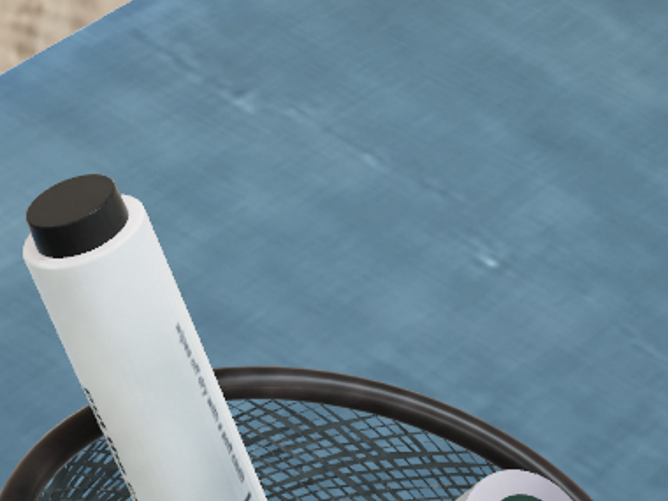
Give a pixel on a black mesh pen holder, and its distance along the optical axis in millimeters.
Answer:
(348,389), 377 millimeters

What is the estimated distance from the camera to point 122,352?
1.118 feet

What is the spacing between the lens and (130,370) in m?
0.342

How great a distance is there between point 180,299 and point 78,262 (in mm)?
18

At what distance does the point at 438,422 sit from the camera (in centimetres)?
37.7

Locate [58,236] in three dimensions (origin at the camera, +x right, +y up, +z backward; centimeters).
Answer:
(-3.4, 0.2, -33.4)

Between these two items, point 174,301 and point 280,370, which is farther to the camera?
point 280,370

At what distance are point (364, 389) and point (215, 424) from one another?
0.109ft

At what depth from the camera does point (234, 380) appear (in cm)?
37.4

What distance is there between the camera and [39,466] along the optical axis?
35.0 cm

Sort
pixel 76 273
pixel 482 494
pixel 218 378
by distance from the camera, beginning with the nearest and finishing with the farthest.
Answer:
pixel 482 494 < pixel 76 273 < pixel 218 378

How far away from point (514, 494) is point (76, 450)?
0.077 meters

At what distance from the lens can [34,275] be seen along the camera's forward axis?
1.112 ft

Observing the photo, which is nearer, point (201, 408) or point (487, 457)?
point (201, 408)

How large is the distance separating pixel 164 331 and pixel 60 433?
0.025 metres

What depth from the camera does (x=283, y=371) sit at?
37.7cm

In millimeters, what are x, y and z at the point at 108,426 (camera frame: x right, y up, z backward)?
(-29, -23, -349)

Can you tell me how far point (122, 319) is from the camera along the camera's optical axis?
338 mm
